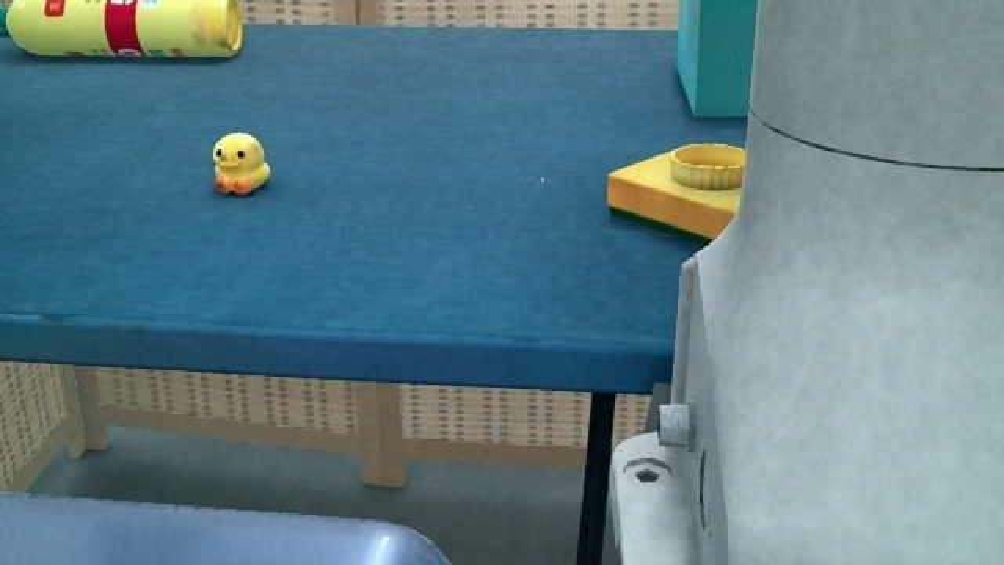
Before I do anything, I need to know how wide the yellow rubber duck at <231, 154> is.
1.2 inches.
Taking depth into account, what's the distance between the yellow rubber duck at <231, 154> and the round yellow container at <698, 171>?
11.4 inches.
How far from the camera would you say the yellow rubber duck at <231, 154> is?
28.8 inches.
